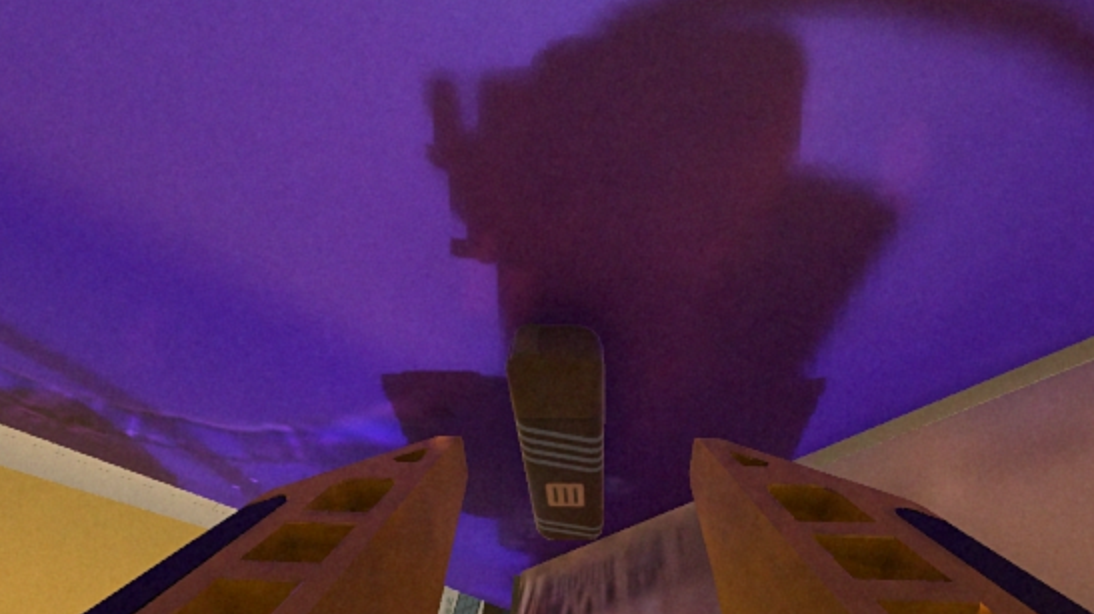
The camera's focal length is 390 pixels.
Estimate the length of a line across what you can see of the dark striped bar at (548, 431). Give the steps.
Physical span ≈ 2.0 cm
Edge pixels: (518, 431), (603, 431)
Apparent span = 603 - 518 = 85 px
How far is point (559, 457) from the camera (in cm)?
9.6
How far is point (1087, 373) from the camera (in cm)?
8.1
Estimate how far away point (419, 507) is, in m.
0.069
